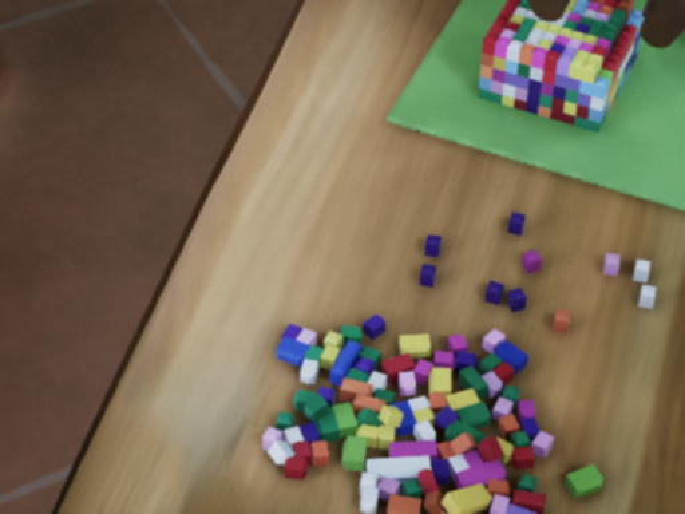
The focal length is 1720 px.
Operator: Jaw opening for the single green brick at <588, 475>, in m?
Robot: 0.013 m.
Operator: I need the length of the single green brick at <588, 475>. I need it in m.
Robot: 0.018 m.
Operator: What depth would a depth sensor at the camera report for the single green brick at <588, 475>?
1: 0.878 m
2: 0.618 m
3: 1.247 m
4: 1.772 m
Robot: 1
